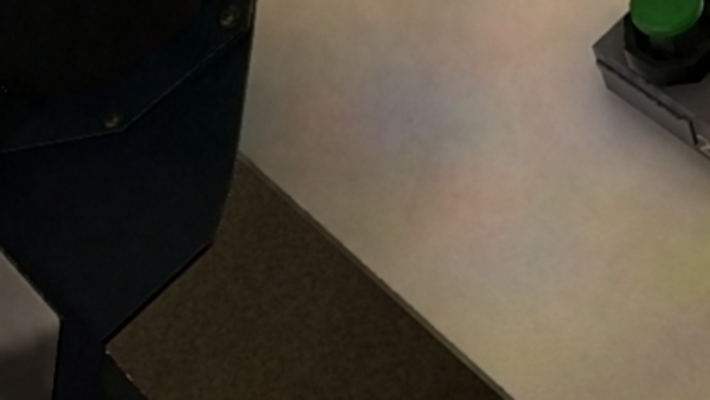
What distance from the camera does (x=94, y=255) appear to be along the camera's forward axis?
62.4 centimetres

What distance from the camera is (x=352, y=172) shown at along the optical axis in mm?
731

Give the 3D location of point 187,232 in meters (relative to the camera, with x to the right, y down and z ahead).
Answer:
(-0.067, 0.013, 0.614)

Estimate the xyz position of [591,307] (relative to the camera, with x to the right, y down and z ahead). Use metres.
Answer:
(0.104, 0.048, 0.651)

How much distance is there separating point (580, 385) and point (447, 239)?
10.0 cm

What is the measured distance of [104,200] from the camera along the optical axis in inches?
25.07

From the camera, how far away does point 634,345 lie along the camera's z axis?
0.635 metres

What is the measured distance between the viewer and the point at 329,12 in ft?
2.586

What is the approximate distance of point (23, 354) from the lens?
0.327 meters

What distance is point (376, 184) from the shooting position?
28.45 inches

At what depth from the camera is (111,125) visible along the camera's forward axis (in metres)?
0.650

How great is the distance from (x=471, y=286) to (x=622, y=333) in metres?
0.075

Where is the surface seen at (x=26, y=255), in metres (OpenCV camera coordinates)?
(-0.136, 0.022, 0.636)

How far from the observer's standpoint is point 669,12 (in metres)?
0.627
